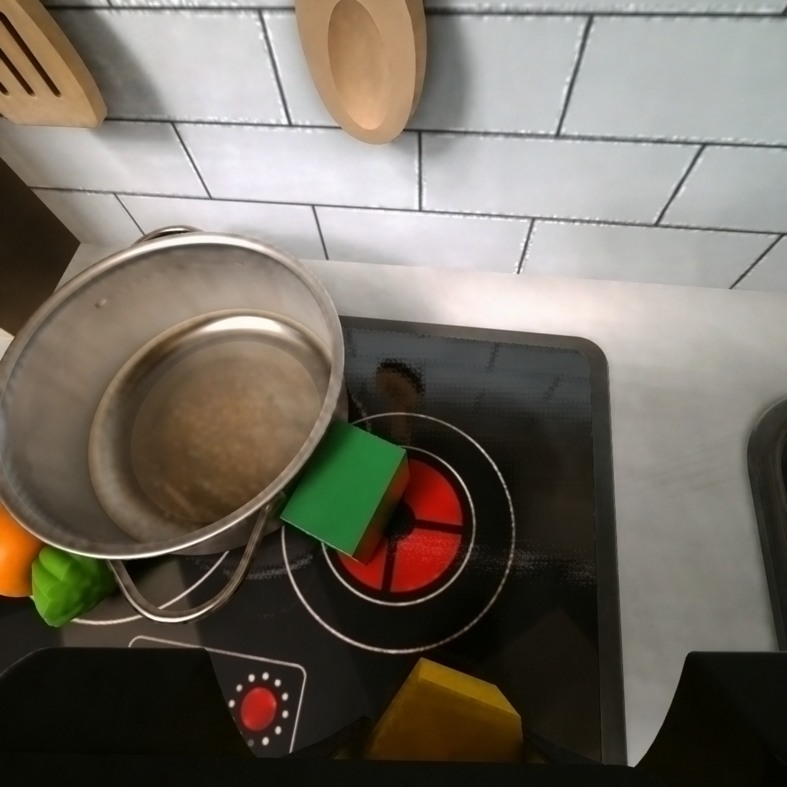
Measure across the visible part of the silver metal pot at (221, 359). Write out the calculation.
Real size ~ 12.0 cm
Edge pixels: (62, 550), (281, 249)
Apparent size = sqrt((281 - 62)**2 + (550 - 249)**2) = 372 px
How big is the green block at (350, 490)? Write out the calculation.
Real size ~ 3.8 cm
Edge pixels: (322, 542), (380, 437)
Apparent size = sqrt((380 - 322)**2 + (542 - 437)**2) = 120 px
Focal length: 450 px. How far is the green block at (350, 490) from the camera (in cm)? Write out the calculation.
Depth = focal length * real size / apparent size = 450 * 3.8 / 120 = 14.2 cm
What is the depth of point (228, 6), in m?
0.141
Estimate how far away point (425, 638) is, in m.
0.161
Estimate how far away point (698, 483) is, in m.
0.180
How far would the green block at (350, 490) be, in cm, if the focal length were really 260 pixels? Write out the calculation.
Depth = focal length * real size / apparent size = 260 * 3.8 / 120 = 8.2 cm
